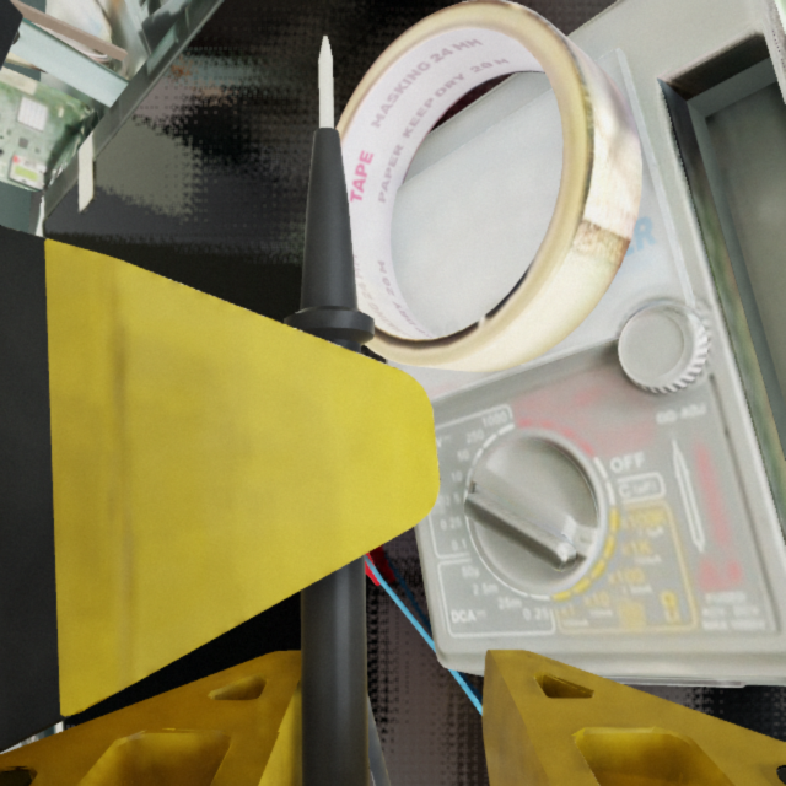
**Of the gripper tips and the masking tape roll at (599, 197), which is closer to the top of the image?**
The masking tape roll at (599, 197).

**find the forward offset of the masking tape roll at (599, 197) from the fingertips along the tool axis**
3.3 inches.

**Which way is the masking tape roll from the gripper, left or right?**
Right.

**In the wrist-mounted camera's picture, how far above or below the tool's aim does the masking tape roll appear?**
2.0 inches up.

